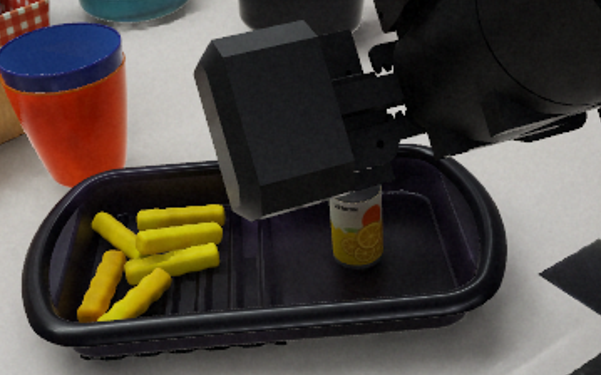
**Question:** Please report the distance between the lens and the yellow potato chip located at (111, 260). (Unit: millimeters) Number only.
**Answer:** 459

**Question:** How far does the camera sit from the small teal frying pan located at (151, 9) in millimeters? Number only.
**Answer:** 761

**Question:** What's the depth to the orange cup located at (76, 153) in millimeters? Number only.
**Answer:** 523

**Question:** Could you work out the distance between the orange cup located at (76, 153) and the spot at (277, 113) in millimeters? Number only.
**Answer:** 288

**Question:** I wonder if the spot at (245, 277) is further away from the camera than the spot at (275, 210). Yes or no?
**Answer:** Yes.

